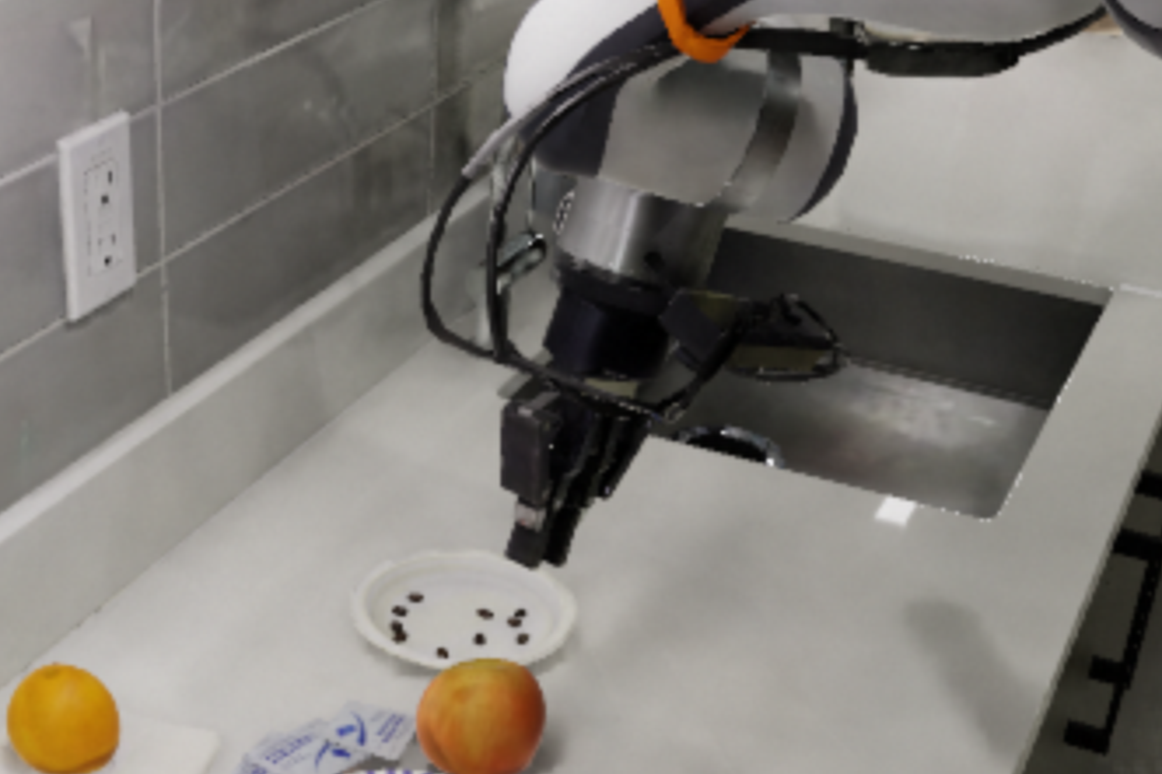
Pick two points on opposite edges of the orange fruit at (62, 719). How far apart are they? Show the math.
True span ≈ 6.3 cm
Edge pixels: (7, 719), (118, 719)
Span in the image = 118 − 7 = 111 px
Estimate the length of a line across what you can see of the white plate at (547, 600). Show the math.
True span ≈ 15.1 cm
Edge pixels: (350, 609), (577, 609)
Span in the image = 577 − 350 = 227 px
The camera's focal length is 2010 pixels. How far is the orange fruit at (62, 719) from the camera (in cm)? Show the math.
Depth = focal length × true span / span in the image = 2010 × 6.3 / 111 = 114.1 cm
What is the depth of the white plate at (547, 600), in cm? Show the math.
Depth = focal length × true span / span in the image = 2010 × 15.1 / 227 = 133.7 cm
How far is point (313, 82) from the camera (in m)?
1.45
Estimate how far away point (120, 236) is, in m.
1.25
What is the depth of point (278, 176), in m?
1.44
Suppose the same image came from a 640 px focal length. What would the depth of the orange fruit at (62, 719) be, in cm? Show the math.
Depth = focal length × true span / span in the image = 640 × 6.3 / 111 = 36.3 cm
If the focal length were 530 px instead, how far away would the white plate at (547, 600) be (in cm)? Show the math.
Depth = focal length × true span / span in the image = 530 × 15.1 / 227 = 35.3 cm
